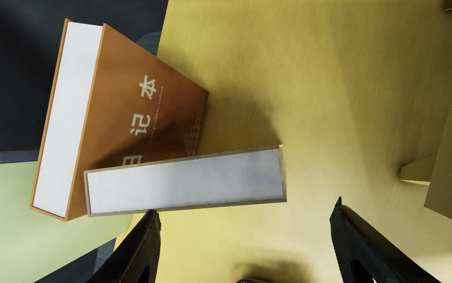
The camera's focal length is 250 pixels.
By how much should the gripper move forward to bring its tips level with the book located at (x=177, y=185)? 0.064 m
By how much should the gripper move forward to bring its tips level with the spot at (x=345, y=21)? 0.377 m
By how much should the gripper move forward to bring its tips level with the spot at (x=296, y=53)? 0.363 m
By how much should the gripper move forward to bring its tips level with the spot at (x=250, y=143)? 0.284 m
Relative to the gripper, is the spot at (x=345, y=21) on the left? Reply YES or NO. NO
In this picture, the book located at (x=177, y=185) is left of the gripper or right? Left
